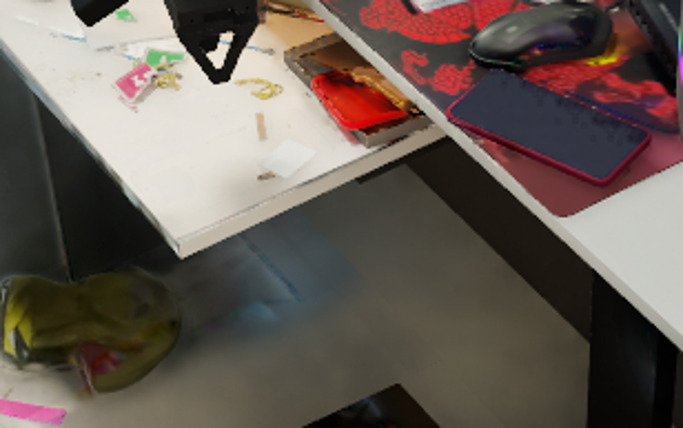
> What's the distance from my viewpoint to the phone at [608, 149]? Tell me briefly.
1.68 metres or so.
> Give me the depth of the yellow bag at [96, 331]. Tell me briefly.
Around 2.81 metres.
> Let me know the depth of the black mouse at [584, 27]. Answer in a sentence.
I'd say 1.77 metres.
